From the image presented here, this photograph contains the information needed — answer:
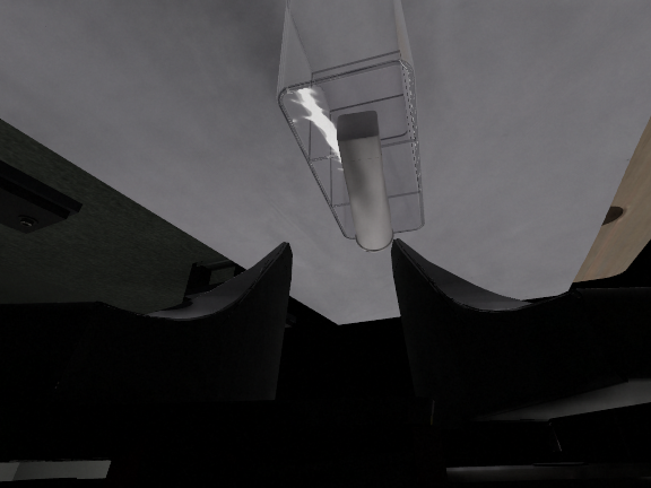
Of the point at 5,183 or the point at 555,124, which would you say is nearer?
the point at 555,124

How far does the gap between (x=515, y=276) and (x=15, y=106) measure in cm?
64.5

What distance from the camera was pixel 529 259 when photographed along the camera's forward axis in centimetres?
46.4

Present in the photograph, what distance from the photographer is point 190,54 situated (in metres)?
0.224

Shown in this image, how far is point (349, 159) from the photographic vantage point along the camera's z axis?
14.0 centimetres

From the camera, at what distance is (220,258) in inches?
71.45

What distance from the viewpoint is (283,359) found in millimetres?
1650

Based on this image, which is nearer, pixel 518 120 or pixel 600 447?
pixel 518 120

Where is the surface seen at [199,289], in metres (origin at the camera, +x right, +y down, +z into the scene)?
(-0.220, 0.082, 0.579)

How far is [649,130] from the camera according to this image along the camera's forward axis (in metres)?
0.278

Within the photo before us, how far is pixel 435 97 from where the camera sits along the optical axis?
9.47 inches

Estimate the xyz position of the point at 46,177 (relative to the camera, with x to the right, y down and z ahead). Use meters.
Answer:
(-1.055, -0.252, 1.293)

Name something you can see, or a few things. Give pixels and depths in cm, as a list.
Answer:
- white tube bottle [375, 221]: 17.5 cm

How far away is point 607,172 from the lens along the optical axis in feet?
0.985

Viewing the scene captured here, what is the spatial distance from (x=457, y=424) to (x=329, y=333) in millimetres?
1605

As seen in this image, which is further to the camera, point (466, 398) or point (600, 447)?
point (600, 447)

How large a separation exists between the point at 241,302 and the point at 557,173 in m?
0.351

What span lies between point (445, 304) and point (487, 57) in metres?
0.214
